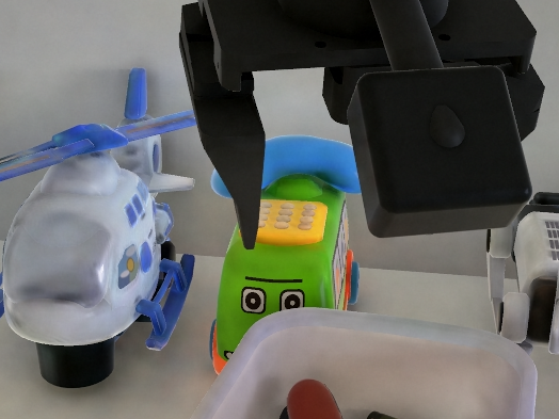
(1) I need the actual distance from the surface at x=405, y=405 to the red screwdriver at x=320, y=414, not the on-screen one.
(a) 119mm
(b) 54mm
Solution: (b)
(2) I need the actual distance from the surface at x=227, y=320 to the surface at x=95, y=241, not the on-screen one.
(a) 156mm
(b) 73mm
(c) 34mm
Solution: (b)
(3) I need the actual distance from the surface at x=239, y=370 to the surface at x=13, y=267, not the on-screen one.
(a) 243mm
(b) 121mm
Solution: (b)
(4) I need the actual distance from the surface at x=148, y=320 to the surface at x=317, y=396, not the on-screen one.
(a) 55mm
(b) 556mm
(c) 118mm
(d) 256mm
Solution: (c)
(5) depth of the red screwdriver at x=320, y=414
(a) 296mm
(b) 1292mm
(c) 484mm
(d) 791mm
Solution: (c)
